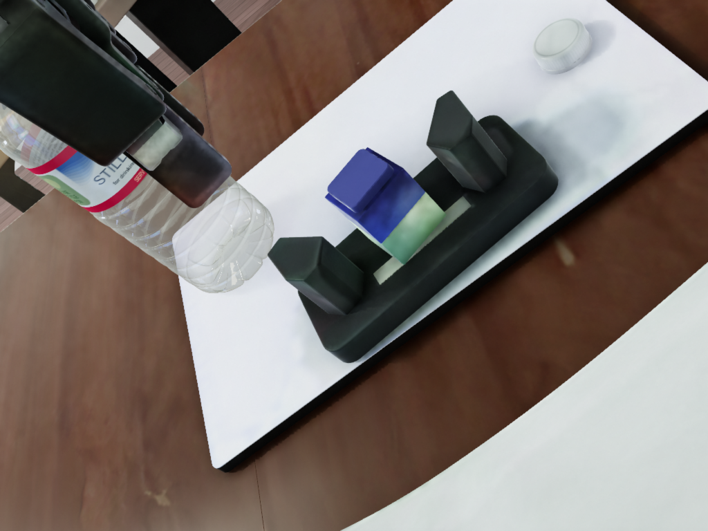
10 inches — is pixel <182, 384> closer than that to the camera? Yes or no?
No.
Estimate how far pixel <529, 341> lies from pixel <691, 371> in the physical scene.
5.7 inches.
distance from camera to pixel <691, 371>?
8.3 inches.
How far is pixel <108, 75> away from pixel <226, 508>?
9.8 inches.
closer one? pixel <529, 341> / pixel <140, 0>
Pixel <529, 341>.
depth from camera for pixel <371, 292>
15.6 inches.
